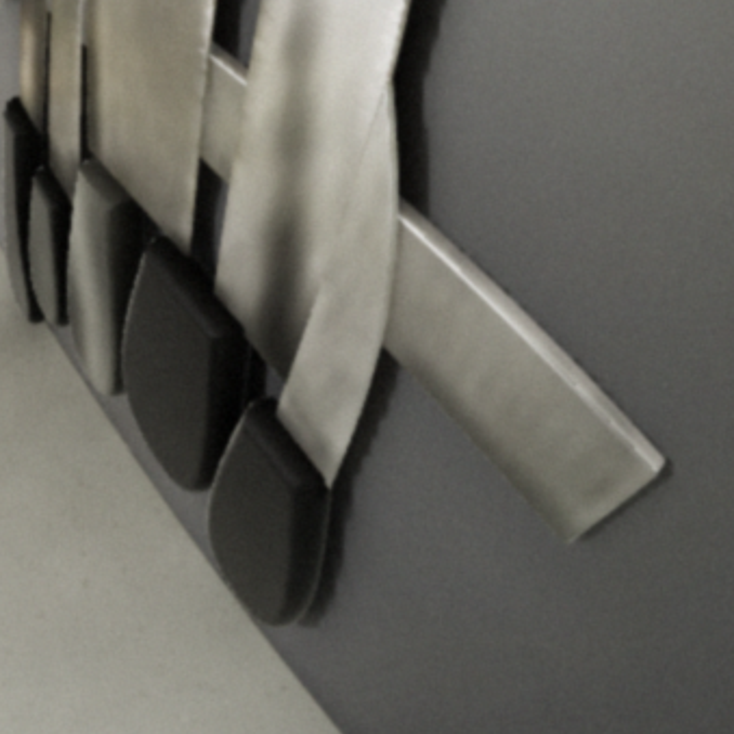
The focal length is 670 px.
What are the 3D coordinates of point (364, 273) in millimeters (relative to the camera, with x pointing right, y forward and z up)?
(0, 161, 23)

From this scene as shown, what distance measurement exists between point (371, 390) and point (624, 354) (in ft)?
0.27

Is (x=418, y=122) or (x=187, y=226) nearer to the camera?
(x=418, y=122)

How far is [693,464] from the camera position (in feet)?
0.41

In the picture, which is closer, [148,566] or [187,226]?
[187,226]

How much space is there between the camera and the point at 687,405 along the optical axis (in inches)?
4.77

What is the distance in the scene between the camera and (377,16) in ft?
0.41

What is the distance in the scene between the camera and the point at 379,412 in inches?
7.57

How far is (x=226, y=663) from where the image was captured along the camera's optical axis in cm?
32.5

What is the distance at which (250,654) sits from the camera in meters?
0.33

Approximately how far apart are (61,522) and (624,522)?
0.30 meters

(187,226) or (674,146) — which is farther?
(187,226)

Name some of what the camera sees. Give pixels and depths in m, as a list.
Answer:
- knife (154, 5): 0.175 m
- magnetic strip (479, 358): 0.148 m

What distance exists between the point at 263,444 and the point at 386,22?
13.8 centimetres

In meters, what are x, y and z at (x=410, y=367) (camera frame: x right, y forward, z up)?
(0.011, 0.166, 0.000)

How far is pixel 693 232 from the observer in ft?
0.35

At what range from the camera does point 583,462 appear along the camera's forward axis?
13.8cm
